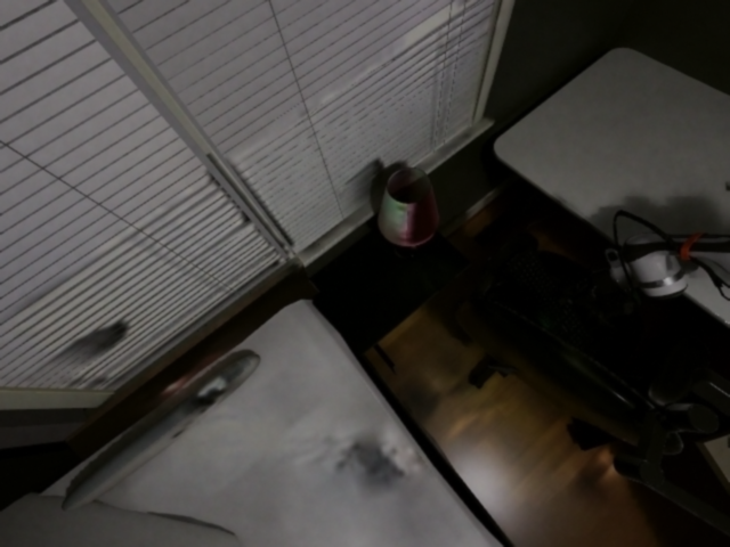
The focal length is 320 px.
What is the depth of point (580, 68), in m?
1.41
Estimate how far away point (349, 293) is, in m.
1.16
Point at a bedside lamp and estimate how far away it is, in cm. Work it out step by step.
Position in the image: (396, 228)
Opposite edges: (381, 205), (438, 220)
Size in pixels = √((438 - 381)² + (220 - 205)²) = 59 px
Physical size ≈ 18.2 cm
Distance from the camera = focal length × physical size / size in pixels = 320 × 18.2 / 59 = 98.7 cm
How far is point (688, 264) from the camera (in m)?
0.84
